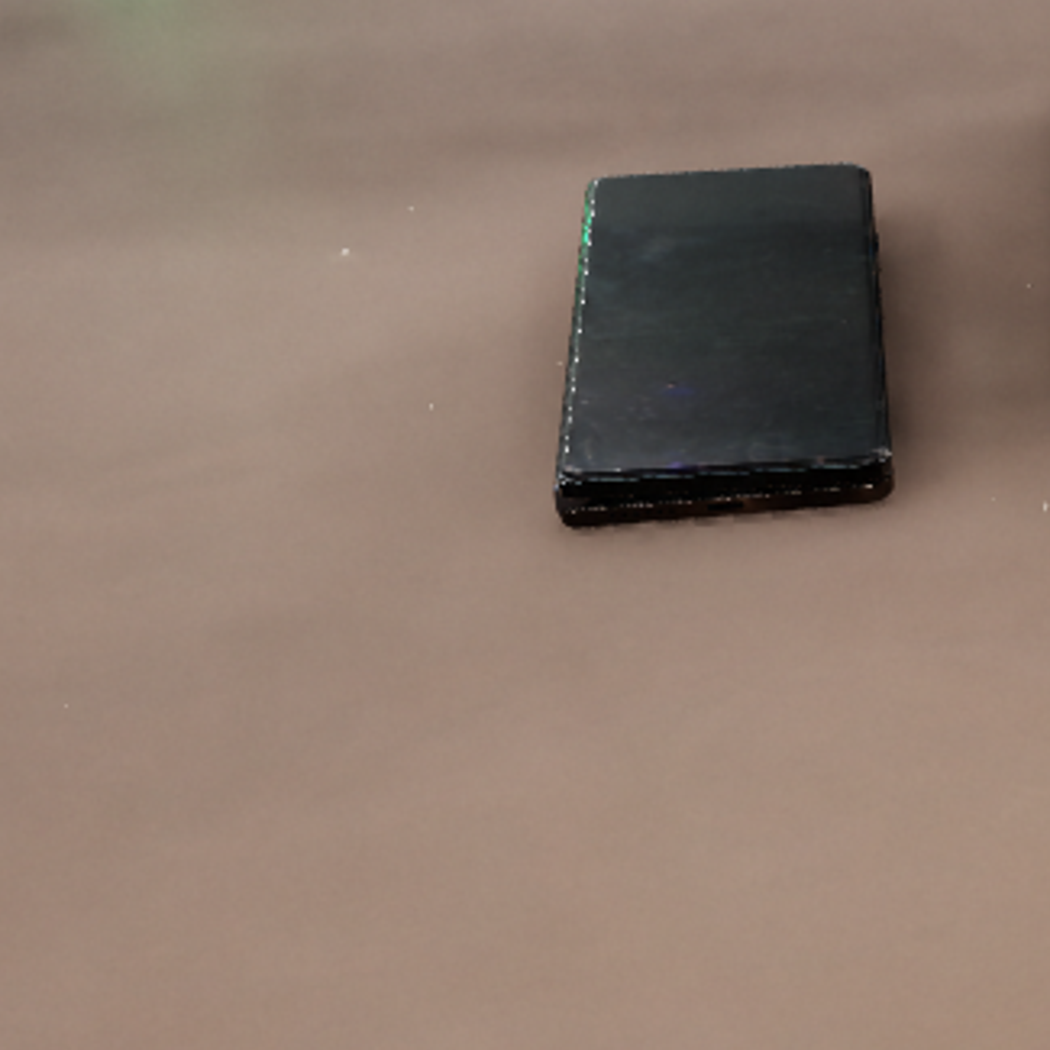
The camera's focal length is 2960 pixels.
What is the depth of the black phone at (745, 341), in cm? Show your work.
Physical size ≈ 7.0 cm
Edges: (568, 353), (881, 332)
Apparent size = √((881 - 568)² + (353 - 332)²) = 314 px
Depth = focal length × physical size / apparent size = 2960 × 7.0 / 314 = 66.0 cm
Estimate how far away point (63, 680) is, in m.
0.590
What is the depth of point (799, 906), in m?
0.506
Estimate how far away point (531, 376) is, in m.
0.688
